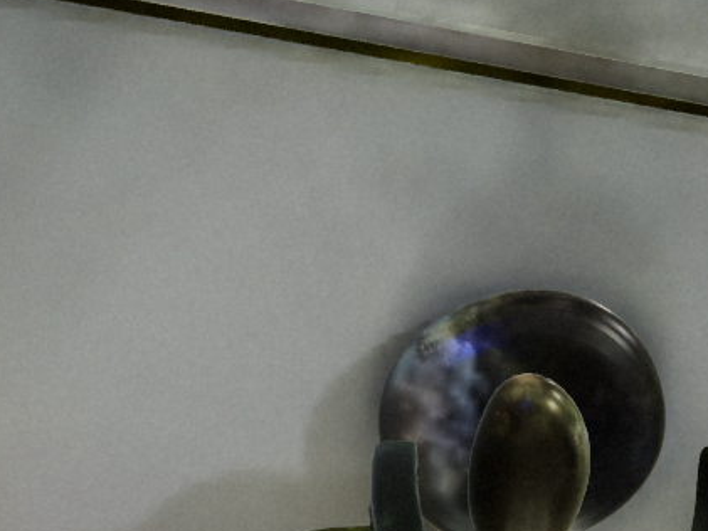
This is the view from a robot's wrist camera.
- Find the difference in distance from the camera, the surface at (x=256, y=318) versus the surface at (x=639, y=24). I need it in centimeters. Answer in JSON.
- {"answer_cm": 2.6}
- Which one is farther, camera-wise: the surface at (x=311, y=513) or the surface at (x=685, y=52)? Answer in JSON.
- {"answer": "surface at (x=311, y=513)"}
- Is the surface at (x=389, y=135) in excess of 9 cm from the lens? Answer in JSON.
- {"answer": true}
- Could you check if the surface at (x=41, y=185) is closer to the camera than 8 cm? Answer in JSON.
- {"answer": false}
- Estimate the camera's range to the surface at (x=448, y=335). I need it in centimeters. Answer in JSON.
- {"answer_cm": 17.5}
